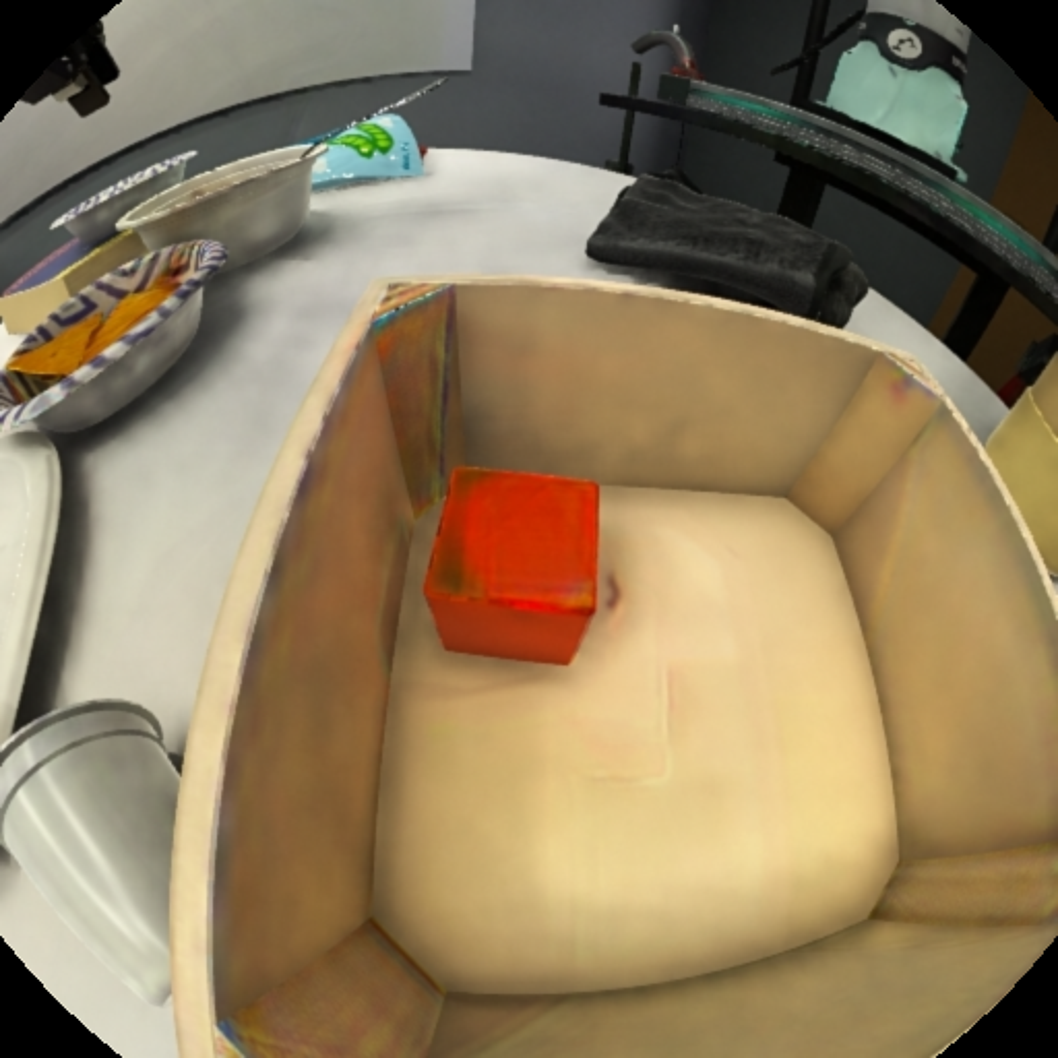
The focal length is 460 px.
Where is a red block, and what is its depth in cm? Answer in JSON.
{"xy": [484, 598], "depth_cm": 7.2}
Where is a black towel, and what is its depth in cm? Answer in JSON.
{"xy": [656, 224], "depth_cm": 19.8}
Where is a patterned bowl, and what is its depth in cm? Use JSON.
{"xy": [149, 348], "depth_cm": 13.5}
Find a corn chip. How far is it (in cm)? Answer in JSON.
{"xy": [52, 358], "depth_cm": 12.8}
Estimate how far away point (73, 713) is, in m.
0.045
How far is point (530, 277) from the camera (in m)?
0.077
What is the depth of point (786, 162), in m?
0.445
